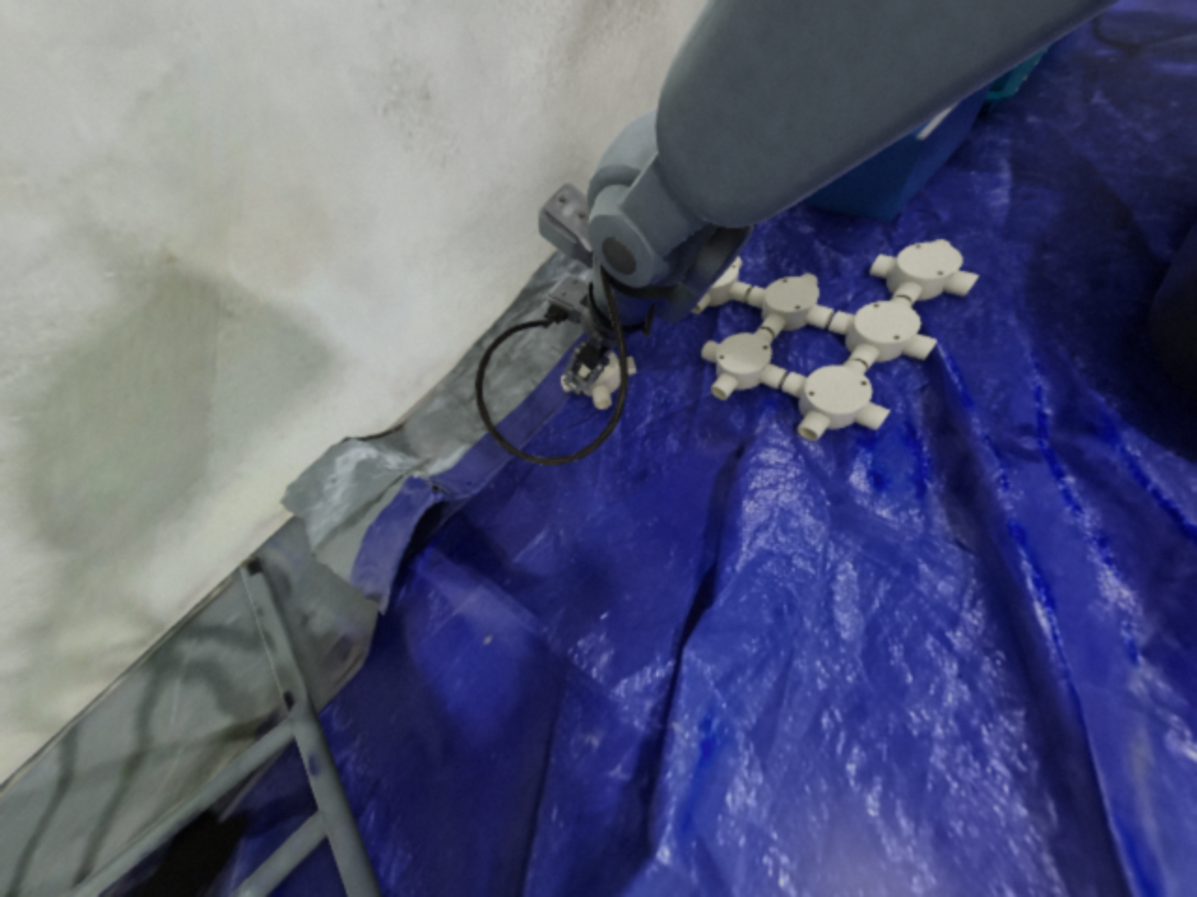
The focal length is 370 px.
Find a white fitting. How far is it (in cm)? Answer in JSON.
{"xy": [822, 408], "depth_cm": 40.7}
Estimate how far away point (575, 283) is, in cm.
40.1
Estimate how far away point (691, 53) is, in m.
0.125
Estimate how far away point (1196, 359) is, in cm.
30.6
